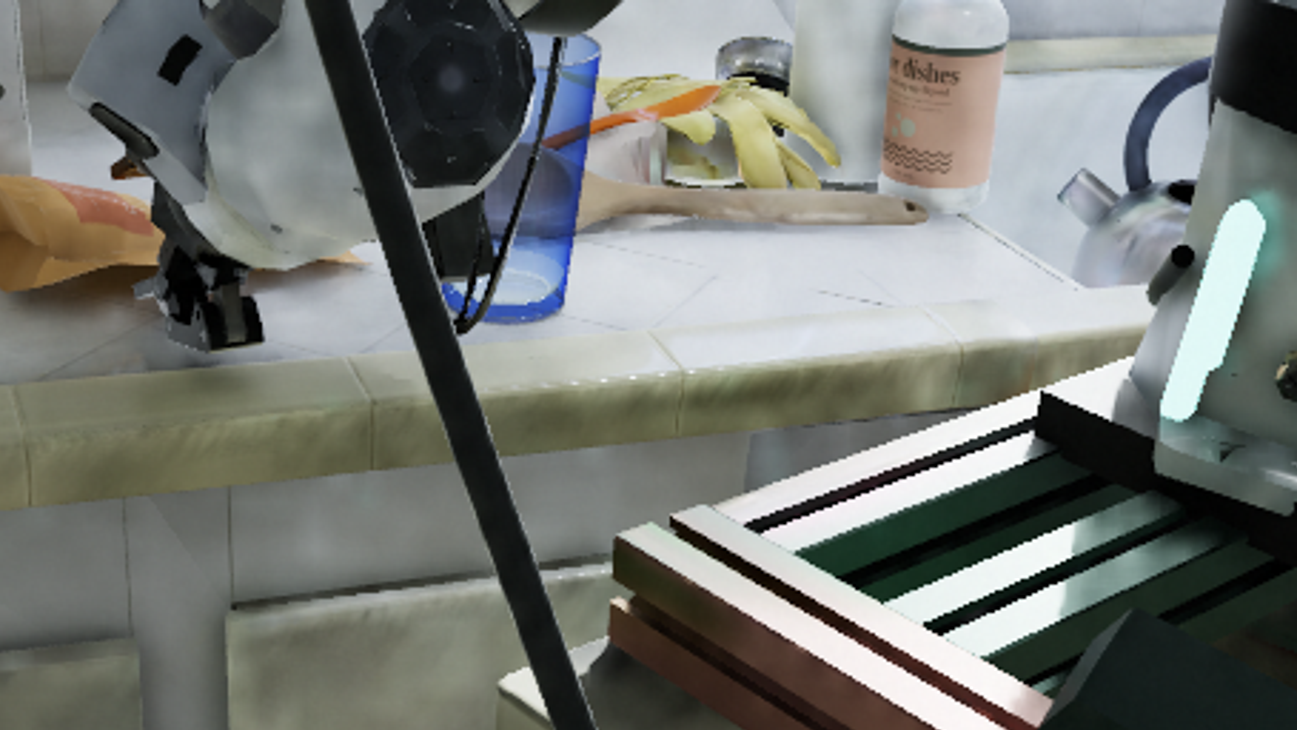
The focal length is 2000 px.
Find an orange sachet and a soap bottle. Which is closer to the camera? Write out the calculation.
Orange sachet: pixel (35, 249), depth ~ 100.7 cm
Soap bottle: pixel (936, 129), depth ~ 117.9 cm
Comparison: 100.7 < 117.9
Answer: orange sachet
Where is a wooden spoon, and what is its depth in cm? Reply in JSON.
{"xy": [867, 206], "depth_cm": 118.3}
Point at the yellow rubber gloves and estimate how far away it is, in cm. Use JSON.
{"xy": [694, 158], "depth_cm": 120.8}
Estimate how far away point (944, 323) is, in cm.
104.2
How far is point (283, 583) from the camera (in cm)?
97.5
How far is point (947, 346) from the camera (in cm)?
102.1
